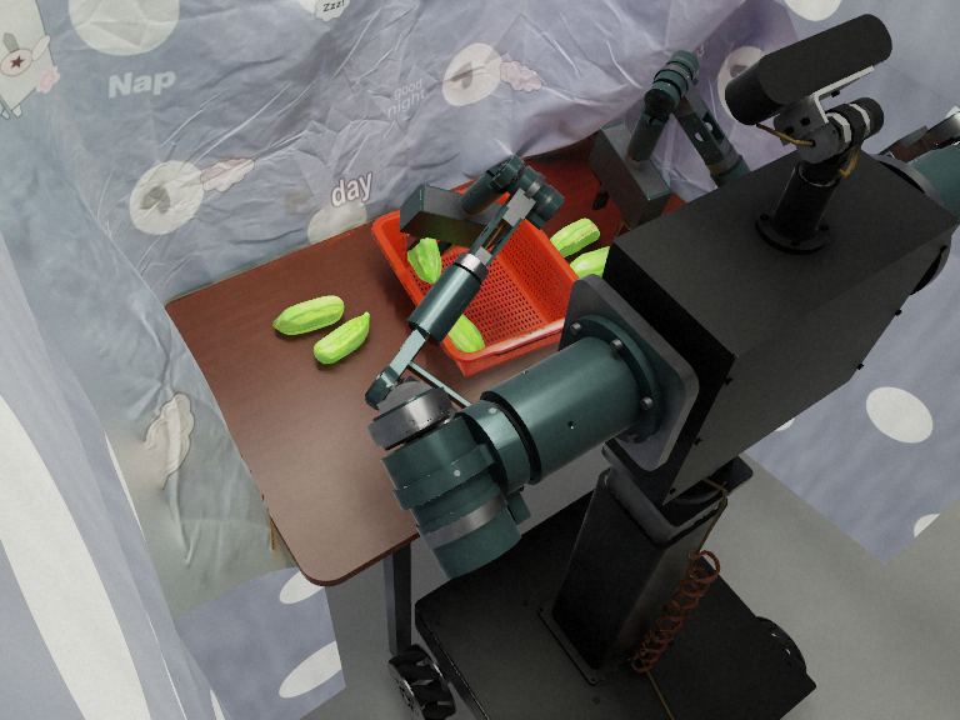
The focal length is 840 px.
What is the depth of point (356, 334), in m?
1.375
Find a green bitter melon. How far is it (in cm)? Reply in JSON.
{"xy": [309, 319], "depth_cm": 138.7}
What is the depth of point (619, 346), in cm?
73.5
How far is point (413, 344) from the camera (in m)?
1.057
